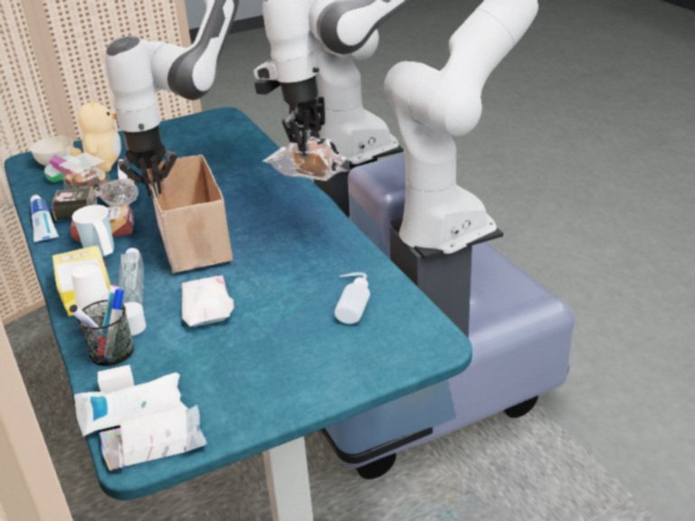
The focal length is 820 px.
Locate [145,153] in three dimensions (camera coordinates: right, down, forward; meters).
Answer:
(-0.434, -0.230, 1.757)

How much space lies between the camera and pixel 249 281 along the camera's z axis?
5.789 feet

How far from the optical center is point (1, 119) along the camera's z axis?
2.538 meters

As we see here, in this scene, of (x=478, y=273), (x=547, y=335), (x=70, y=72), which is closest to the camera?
(x=547, y=335)

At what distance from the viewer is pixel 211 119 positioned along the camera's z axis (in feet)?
8.198

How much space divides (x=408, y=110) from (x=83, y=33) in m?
1.434

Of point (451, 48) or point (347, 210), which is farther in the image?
point (347, 210)

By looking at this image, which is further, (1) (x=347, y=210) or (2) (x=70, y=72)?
(2) (x=70, y=72)

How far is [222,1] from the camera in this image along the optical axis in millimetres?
1679

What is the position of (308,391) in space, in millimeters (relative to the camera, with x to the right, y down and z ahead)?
(-71, 234, 1468)

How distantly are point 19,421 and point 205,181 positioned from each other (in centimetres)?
161.0

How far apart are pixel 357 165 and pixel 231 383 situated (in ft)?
3.004

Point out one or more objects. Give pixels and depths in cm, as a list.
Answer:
- white package (144, 435): 135.3 cm
- yellow plush toy (100, 118): 217.1 cm
- round bowl (61, 145): 232.5 cm
- bread (327, 165): 171.8 cm

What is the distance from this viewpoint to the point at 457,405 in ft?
7.050

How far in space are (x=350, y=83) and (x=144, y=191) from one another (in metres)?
0.605

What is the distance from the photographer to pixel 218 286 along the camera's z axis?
1710 millimetres

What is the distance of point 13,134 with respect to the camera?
8.492ft

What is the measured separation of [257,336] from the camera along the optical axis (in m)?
1.607
